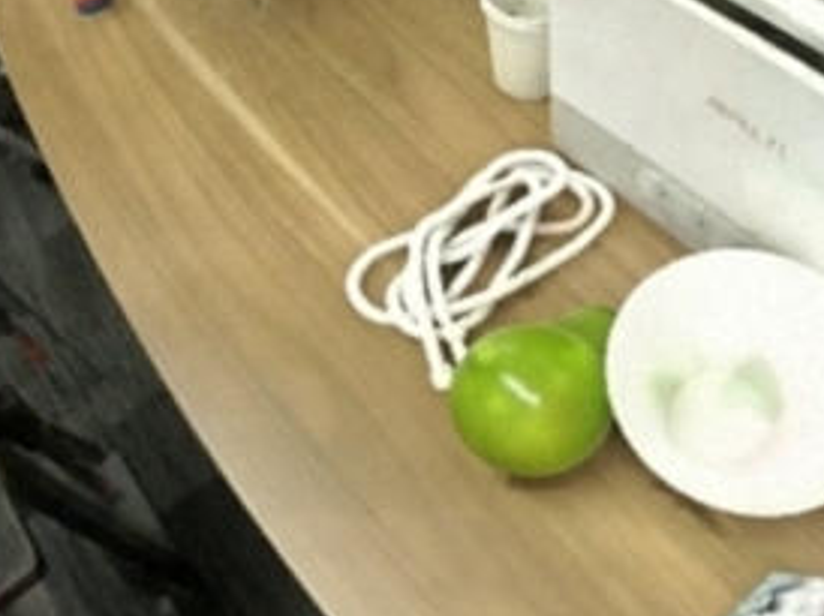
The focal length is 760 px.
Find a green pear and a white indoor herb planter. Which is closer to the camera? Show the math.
Green pear: pixel (554, 395), depth ~ 27.5 cm
White indoor herb planter: pixel (732, 109), depth ~ 30.6 cm
Depths: 27.5 < 30.6
Answer: green pear
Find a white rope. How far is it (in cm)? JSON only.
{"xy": [536, 169], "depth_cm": 42.4}
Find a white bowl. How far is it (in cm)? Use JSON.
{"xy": [759, 425], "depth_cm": 32.7}
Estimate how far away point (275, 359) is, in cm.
35.2
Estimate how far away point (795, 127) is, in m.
0.283
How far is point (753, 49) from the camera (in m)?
0.277
